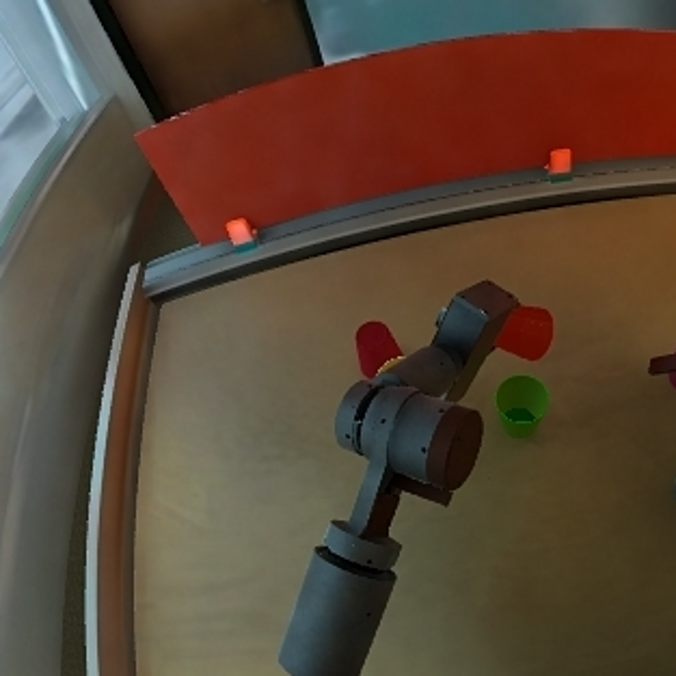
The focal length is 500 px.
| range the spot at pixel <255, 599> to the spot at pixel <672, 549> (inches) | 24 |
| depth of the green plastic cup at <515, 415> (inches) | 28 |
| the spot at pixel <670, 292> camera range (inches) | 30 |
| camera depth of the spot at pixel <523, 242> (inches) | 36 |
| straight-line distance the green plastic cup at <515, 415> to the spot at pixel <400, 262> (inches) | 15 |
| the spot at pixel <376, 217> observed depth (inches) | 40 |
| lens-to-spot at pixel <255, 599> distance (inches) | 26 |
